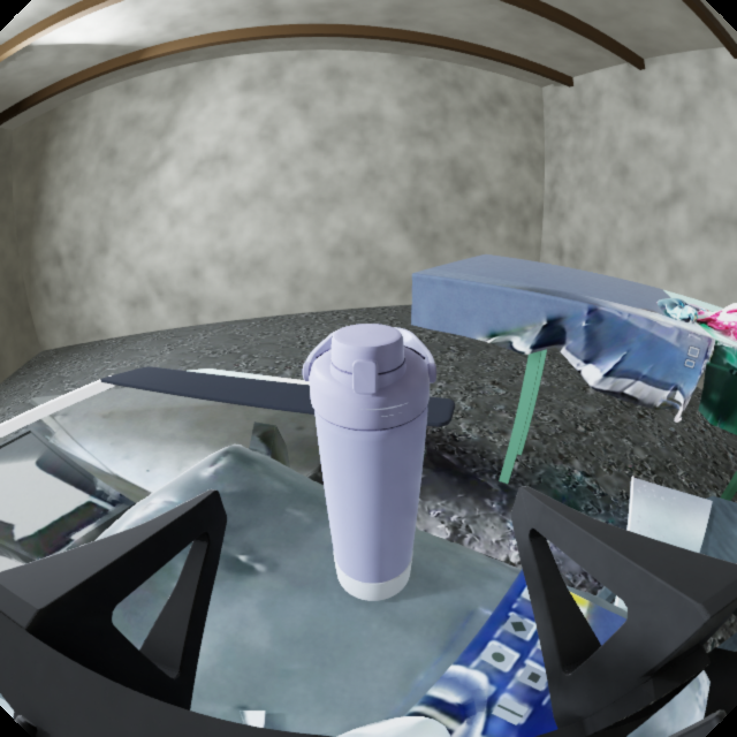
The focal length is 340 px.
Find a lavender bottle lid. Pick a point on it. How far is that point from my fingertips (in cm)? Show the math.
Where the fingertips would meet: at (368, 510), depth ≈ 10.3 cm
Lavender bottle lid: at (373, 362), depth ≈ 16.0 cm
Forward = object depth - fingertip depth = 16.0 - 10.3 = 5.7 cm
Right of the fingertips ≈ 0.2 cm
Down from the fingertips ≈ -4.8 cm
Total distance = √(forward² + right² + down²) = √(5.7² + 0.2² + (-4.8)²) = 7.5 cm
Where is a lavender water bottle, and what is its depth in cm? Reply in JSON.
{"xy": [356, 473], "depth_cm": 18.6}
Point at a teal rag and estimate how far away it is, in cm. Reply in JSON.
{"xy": [677, 308], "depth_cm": 47.0}
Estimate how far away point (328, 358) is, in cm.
19.5
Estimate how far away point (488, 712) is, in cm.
15.3
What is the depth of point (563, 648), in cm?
6.2
